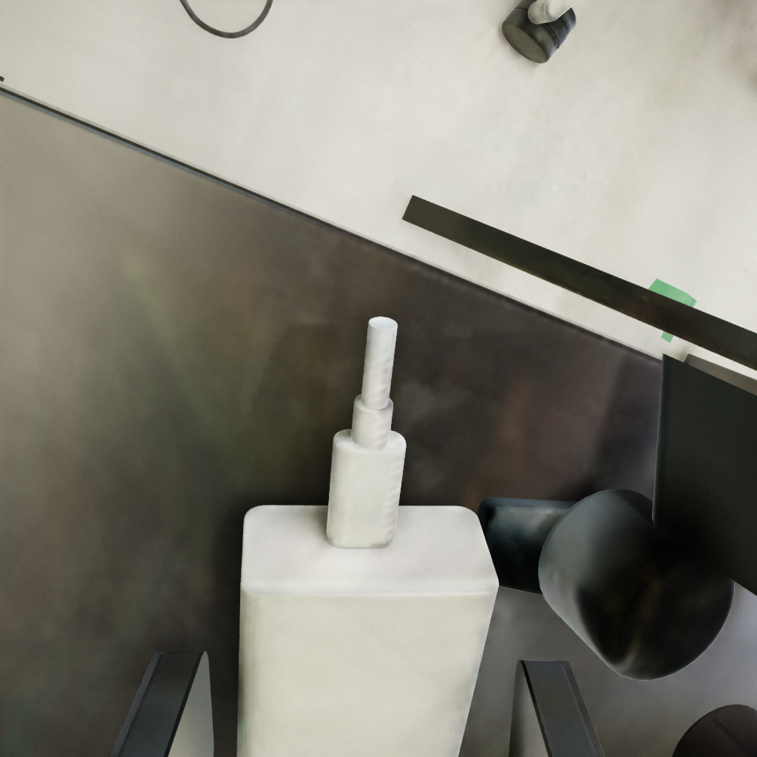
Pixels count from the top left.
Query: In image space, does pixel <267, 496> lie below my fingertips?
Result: no
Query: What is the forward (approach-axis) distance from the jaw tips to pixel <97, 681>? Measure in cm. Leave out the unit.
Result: 1.6
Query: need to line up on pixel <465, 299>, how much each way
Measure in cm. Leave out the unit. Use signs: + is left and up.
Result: [-1.7, +5.6]
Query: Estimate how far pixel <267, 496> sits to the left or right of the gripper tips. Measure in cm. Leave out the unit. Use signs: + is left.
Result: +1.7
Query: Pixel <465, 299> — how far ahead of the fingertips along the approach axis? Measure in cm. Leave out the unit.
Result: 3.3
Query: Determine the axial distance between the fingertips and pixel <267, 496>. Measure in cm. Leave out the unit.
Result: 2.4
